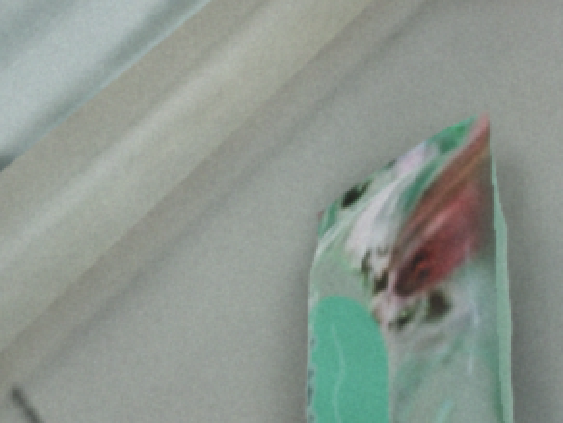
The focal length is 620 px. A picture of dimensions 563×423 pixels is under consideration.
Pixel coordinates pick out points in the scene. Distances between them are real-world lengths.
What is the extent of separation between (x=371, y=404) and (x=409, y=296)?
31mm

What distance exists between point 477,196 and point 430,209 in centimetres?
1.4

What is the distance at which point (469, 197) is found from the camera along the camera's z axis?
0.566 ft

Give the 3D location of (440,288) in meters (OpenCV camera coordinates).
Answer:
(0.043, 0.021, 0.163)

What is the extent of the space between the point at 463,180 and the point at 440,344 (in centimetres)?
4.9

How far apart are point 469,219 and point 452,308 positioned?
0.085ft

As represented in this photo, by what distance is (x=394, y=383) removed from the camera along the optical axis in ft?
0.525

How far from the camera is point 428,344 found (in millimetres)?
158

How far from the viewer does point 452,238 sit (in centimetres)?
16.7

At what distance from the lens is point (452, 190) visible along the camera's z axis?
175mm

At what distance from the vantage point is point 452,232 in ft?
0.551

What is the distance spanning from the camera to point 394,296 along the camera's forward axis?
170 millimetres

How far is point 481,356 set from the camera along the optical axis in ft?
0.507

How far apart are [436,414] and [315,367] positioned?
0.045 meters

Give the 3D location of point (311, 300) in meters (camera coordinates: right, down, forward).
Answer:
(0.010, 0.029, 0.202)

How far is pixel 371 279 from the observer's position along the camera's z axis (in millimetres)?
178

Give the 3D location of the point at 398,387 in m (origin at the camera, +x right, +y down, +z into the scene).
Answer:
(0.031, 0.047, 0.159)
